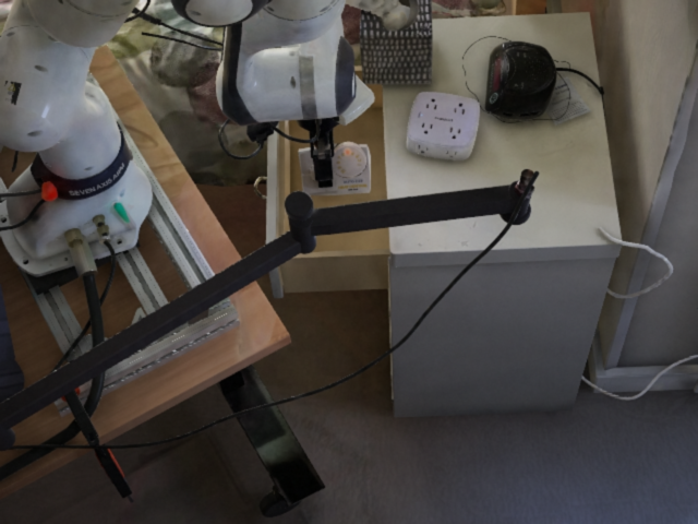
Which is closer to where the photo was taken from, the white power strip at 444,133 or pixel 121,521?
white power strip at 444,133

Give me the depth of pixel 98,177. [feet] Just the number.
5.6

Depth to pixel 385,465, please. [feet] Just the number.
8.2

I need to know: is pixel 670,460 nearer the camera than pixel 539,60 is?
no

